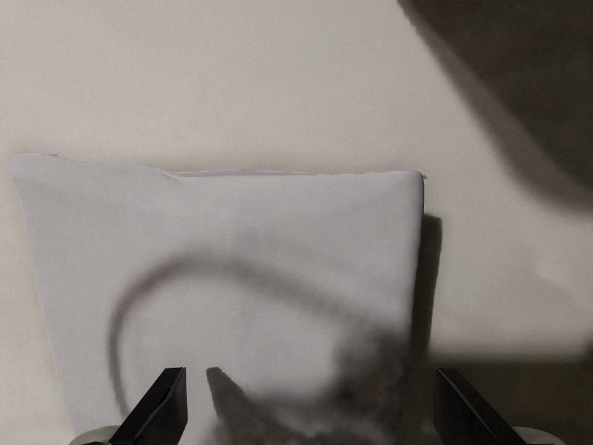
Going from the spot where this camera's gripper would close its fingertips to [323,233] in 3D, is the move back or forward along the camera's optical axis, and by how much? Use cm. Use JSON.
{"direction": "back", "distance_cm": 2.7}

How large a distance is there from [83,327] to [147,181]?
7.4 centimetres

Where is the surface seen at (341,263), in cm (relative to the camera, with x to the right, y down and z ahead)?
(1.4, 1.2, 10.7)

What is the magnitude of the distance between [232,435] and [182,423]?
3.8 centimetres

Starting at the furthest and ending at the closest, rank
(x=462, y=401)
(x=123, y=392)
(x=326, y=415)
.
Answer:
(x=123, y=392), (x=326, y=415), (x=462, y=401)

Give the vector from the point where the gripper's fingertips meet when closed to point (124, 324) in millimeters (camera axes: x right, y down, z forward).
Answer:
(-75, -16, 9)

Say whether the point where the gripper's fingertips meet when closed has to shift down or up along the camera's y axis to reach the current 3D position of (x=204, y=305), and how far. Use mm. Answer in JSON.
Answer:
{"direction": "up", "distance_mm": 27}

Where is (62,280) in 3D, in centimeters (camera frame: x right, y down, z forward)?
(-10.0, 2.5, 14.9)

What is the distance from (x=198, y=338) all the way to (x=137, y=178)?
65mm

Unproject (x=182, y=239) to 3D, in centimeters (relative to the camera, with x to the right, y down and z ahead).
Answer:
(-4.1, 0.6, 12.4)

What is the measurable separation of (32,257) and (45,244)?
0.044 ft

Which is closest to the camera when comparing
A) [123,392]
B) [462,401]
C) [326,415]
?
[462,401]

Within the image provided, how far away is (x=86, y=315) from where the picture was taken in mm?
148

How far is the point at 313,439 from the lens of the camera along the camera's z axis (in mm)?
129

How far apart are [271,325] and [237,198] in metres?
0.045

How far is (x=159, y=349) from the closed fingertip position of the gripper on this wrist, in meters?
0.061

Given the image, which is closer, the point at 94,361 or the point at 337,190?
the point at 337,190

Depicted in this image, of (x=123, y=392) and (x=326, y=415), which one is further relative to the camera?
(x=123, y=392)

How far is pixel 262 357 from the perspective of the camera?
12.4 centimetres

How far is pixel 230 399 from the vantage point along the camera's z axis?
5.33 inches

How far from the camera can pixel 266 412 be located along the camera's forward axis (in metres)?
0.132

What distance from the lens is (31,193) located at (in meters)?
0.141

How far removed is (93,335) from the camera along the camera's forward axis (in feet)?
0.491

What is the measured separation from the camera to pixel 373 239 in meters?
0.102

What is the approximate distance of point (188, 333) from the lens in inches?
5.22

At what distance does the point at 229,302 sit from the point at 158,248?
0.034 metres

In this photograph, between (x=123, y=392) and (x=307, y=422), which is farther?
(x=123, y=392)
